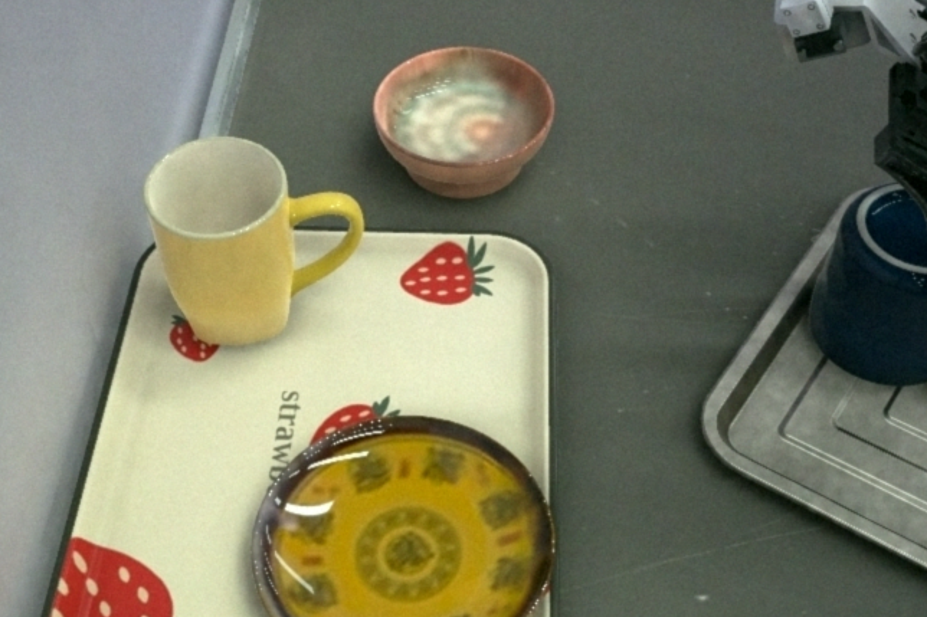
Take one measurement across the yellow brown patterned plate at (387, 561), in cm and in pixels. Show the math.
Real span ≈ 15.6 cm
Edges: (250, 545), (555, 545)
Span in the image = 555 - 250 = 305 px
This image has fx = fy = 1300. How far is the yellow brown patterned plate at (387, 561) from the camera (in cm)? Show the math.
Depth = focal length · real span / span in the image = 1300 · 15.6 / 305 = 66.5 cm
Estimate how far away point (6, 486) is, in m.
0.628
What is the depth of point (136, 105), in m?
0.817
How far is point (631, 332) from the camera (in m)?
0.781
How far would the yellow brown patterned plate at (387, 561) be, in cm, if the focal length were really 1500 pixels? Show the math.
Depth = focal length · real span / span in the image = 1500 · 15.6 / 305 = 76.7 cm
